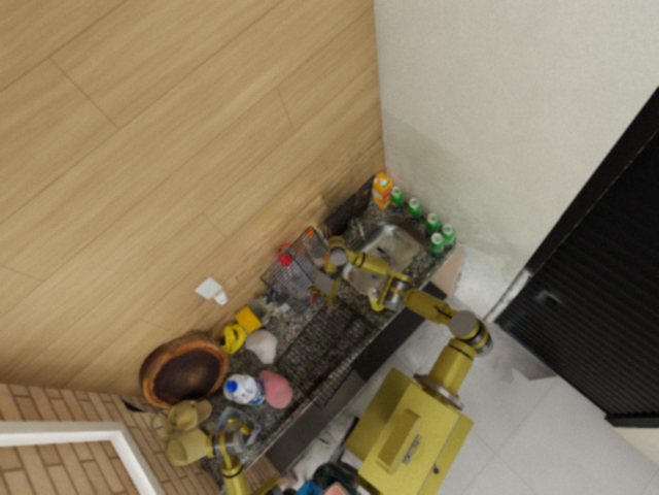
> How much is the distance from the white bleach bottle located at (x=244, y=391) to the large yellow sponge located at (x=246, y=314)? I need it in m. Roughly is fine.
0.4
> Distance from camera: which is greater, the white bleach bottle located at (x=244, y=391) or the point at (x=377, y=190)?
point at (x=377, y=190)
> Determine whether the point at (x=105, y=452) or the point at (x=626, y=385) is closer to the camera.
point at (x=105, y=452)
